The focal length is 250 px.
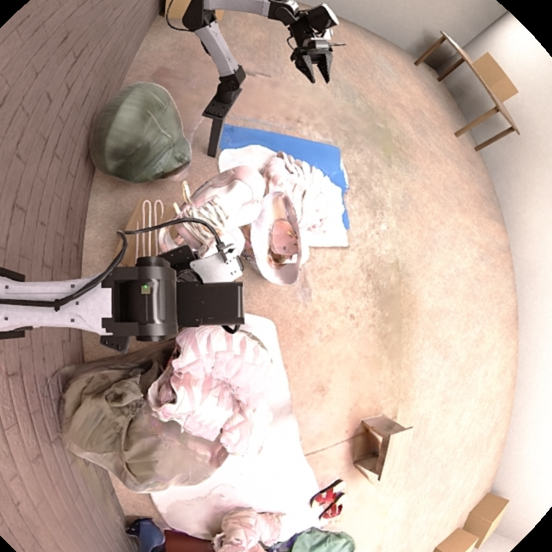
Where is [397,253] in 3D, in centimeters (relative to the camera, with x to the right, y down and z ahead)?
(74.3, -14.0, 141.8)

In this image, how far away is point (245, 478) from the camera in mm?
900

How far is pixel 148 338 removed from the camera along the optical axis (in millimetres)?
219

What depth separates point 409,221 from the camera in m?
1.516

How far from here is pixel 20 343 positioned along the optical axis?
1.296ft

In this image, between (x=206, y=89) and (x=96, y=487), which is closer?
(x=96, y=487)

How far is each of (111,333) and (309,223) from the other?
0.984 metres

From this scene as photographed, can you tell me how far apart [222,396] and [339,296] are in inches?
30.53

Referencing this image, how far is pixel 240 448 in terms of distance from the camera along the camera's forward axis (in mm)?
569

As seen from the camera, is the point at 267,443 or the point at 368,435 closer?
the point at 267,443

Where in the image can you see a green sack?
[153,140]

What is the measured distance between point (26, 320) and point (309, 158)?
4.523ft

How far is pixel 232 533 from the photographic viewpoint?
0.654 metres

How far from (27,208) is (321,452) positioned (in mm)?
1563

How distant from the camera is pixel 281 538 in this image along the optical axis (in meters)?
0.761

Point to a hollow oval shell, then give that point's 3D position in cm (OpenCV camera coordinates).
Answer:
(278, 209), at (0.9, -18.3, 67.4)

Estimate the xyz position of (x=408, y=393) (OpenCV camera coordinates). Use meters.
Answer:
(0.841, 0.730, 1.314)

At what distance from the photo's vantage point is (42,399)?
44.0 centimetres
